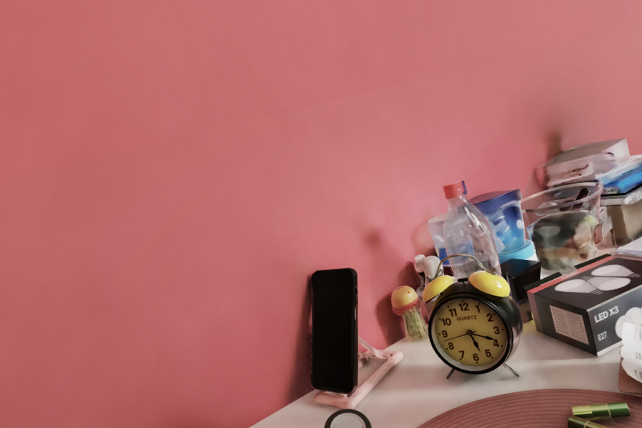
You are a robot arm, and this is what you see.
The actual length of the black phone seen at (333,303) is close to 17.7 cm.
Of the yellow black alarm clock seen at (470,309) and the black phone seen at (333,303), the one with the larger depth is the black phone.
